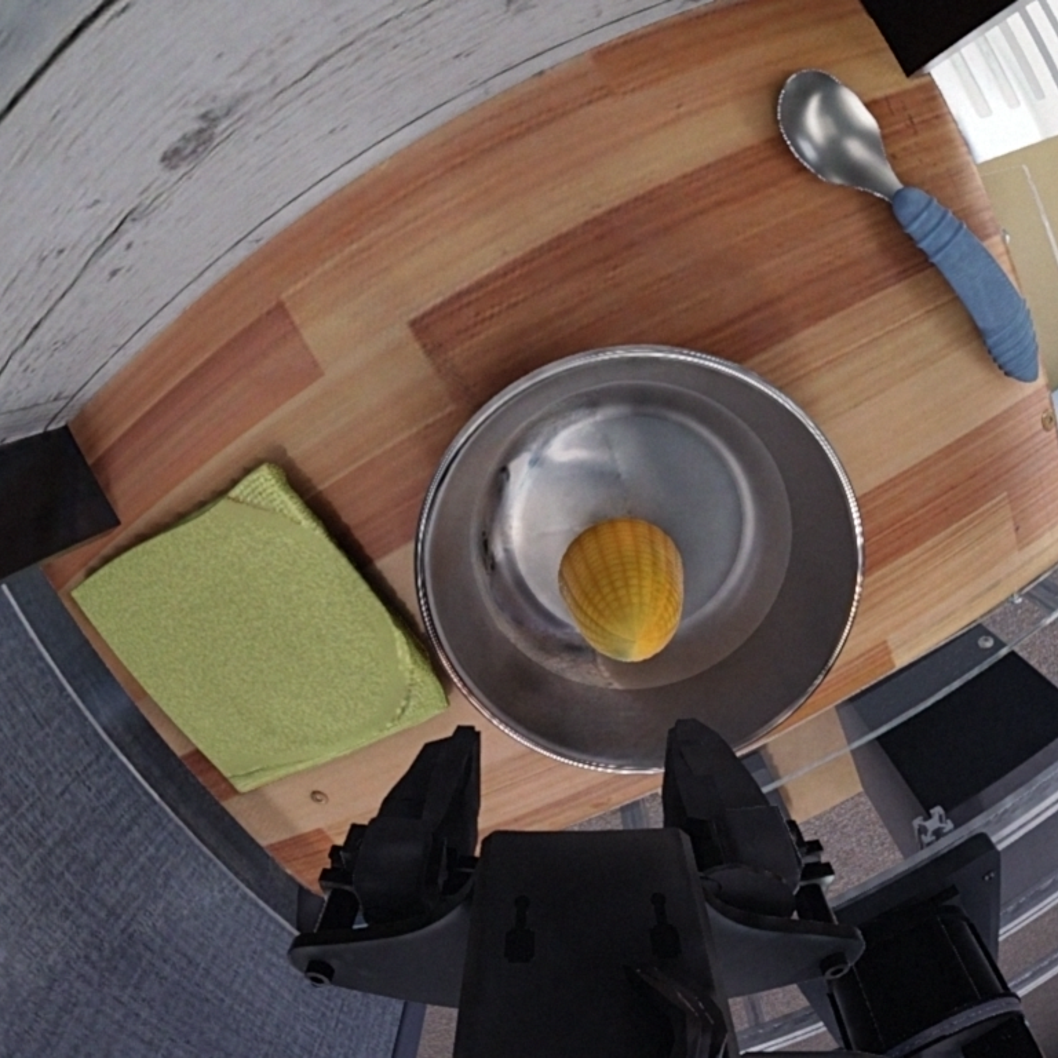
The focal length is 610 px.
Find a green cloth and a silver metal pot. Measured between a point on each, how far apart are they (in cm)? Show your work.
Green cloth: pixel (211, 620), depth ≈ 19.3 cm
Silver metal pot: pixel (761, 580), depth ≈ 19.1 cm
Offset across the image ≈ 19.0 cm
Depth offset = 19.3 - 19.1 = 0.2 cm
Straight-line distance = √(offset across the image² + depth offset²) = √(19.0² + 0.2²) = 19.0 cm
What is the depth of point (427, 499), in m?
0.141
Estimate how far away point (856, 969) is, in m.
0.231
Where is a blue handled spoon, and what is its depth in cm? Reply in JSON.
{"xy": [813, 124], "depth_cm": 15.0}
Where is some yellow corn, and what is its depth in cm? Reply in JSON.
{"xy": [617, 594], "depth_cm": 16.2}
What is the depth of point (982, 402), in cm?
18.0
